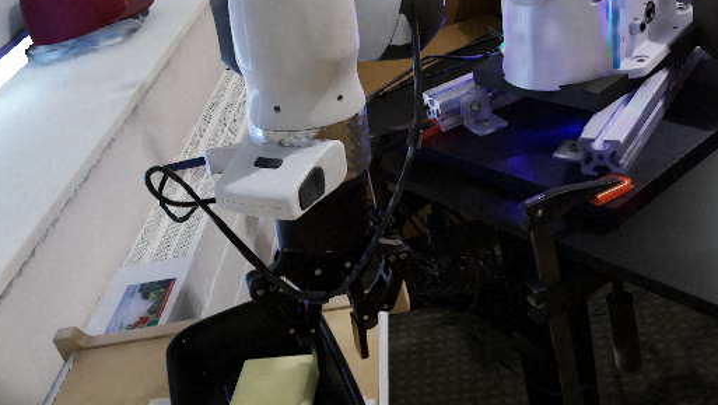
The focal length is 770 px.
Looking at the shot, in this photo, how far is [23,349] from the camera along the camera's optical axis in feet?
2.902

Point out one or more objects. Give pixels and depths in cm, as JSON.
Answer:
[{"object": "dark red cap", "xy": [53, 9], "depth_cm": 149.7}, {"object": "pale yellow sponge", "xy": [282, 394], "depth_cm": 65.2}]

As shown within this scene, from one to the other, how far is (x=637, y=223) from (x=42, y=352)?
2.256 ft

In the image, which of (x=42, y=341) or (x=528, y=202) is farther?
(x=42, y=341)

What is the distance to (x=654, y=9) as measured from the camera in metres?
0.825

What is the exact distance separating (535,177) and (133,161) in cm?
71.3

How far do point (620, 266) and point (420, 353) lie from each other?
1086 mm

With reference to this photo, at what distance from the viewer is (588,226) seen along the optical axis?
2.384ft

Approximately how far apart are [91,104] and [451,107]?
0.654 metres

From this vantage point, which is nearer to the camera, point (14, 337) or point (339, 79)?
point (339, 79)

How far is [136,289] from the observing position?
105.9cm

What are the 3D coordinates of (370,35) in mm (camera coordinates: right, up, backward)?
(8, 128, -594)

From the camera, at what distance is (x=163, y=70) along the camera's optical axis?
141.5cm

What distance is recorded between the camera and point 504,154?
2.715 ft

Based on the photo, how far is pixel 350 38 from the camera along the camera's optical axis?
1.703 ft

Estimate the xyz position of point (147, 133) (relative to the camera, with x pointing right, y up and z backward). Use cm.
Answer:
(-36.4, 11.8, -130.7)

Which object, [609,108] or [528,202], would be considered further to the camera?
[609,108]

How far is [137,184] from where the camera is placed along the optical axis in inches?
48.81
